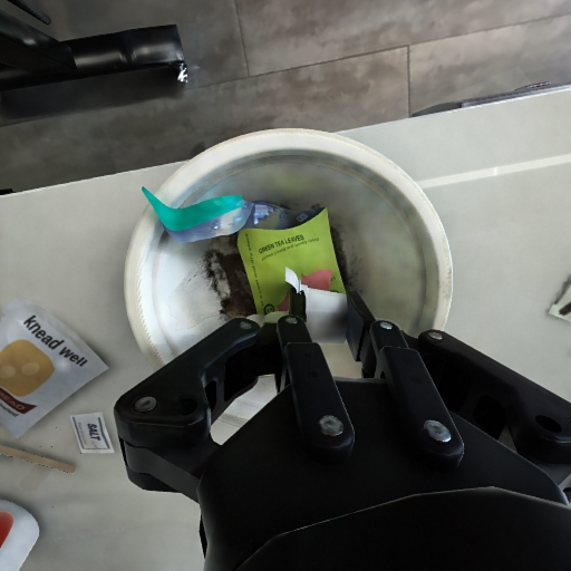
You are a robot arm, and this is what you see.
Prompt: Report the depth value at the salt packet located at (95, 432). In centimeters, please. Round it. Spell it out.
Response: Twenty-four centimetres.

Prompt: Say the depth of the green packet located at (306, 242). In centimeters, please. Round it. Spell it out.
Response: Sixteen centimetres.

Prompt: What's the depth of pixel (434, 367) in this frame? In centimeters, please. Round it. Spell it out.
Response: Twelve centimetres.

Prompt: Is the wooden stirrer located at (35, 457) or the white packet located at (29, 374) the nearer one?
Response: The white packet.

Prompt: How far away does pixel (454, 103) sit from the point where this was shot? In centimeters, please. Round it. Spell it out.
Response: Twenty-one centimetres.

Prompt: If I'm looking through this camera, how far away is pixel (172, 424)? In centimeters, please. Round it. Spell it out.
Response: Eight centimetres.

Prompt: Pixel (323, 454) is it farther from camera than pixel (454, 89)?
Response: No.

